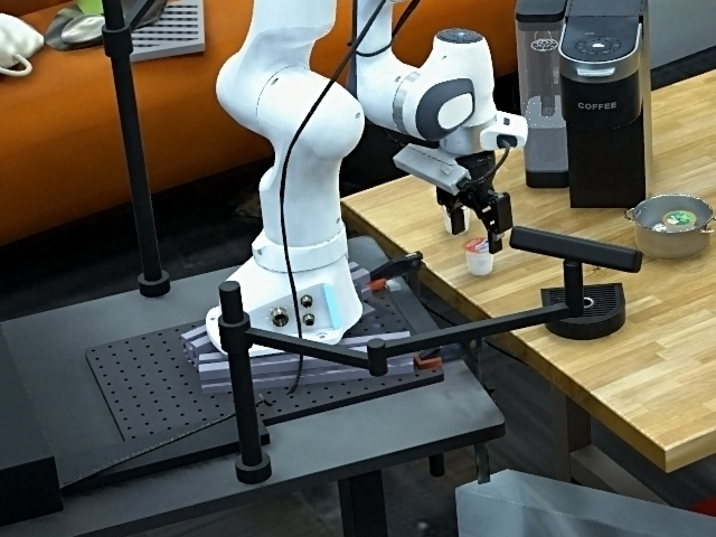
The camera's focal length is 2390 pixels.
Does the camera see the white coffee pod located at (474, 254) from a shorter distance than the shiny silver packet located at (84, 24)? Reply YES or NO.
YES

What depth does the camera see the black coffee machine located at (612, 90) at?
11.7 feet

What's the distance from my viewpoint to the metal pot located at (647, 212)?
12.1 feet

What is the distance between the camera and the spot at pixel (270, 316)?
11.0 feet

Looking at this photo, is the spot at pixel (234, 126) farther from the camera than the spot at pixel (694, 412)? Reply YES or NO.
YES

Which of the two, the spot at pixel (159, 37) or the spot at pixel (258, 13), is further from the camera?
The spot at pixel (159, 37)

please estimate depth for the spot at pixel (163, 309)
11.9 feet

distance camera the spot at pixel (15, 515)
10.4 feet

